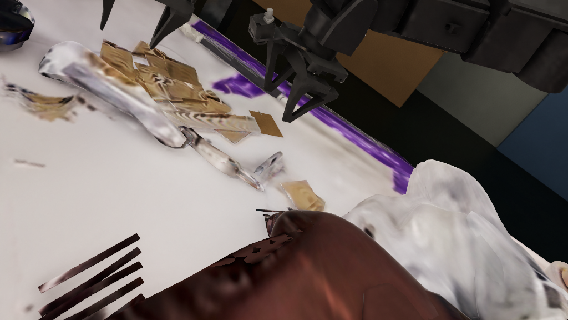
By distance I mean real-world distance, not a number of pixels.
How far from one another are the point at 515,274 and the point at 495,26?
1.019 feet

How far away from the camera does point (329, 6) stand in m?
0.71

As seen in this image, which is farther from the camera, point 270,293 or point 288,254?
point 288,254

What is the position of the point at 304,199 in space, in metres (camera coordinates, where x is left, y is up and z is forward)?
(-0.026, -0.050, 0.680)

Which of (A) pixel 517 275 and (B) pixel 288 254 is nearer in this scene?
(B) pixel 288 254

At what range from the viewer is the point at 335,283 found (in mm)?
464

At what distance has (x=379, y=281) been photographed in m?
0.49

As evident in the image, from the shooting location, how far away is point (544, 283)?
2.068 ft

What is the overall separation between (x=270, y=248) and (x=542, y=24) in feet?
1.59

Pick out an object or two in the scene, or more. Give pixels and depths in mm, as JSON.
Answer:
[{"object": "tan flat square", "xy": [303, 192], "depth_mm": 690}]

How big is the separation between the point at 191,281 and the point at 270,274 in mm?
65

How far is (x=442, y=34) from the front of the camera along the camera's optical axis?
718 mm

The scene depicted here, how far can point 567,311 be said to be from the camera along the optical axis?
0.58m

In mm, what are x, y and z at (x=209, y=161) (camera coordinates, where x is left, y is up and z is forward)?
(87, -2, 639)

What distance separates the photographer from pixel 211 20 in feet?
3.56

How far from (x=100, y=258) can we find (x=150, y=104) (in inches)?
9.22

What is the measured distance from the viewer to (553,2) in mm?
719
